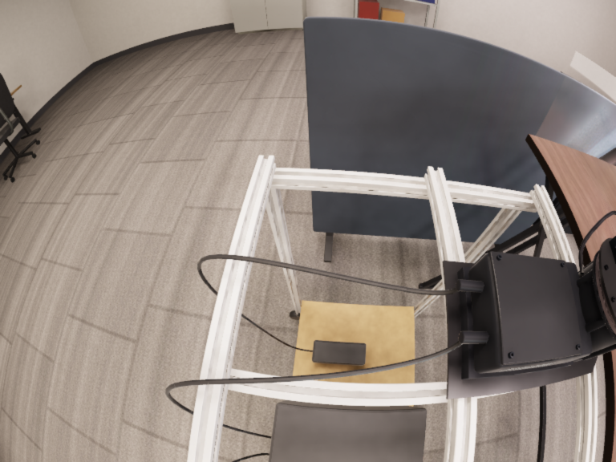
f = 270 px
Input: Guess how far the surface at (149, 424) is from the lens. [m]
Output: 0.680 m
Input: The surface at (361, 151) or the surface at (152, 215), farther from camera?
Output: the surface at (152, 215)
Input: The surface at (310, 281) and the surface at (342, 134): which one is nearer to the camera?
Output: the surface at (342, 134)
